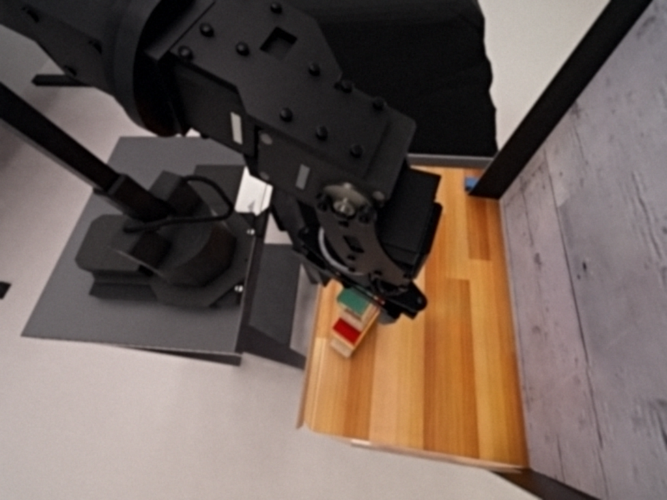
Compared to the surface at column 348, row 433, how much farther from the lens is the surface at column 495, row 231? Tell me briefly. 9 cm, approximately.
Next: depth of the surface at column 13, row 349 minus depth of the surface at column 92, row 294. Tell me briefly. About 75 cm.
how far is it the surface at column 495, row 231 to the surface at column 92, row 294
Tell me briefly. ~58 cm
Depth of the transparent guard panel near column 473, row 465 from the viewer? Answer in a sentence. It's 31 cm away.
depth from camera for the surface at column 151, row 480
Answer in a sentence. I'd say 94 cm.
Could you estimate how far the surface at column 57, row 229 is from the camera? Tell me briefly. Maybe 138 cm.
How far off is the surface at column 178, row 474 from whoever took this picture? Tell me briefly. Around 94 cm.
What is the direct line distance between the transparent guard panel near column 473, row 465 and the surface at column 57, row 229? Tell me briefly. Just about 181 cm.
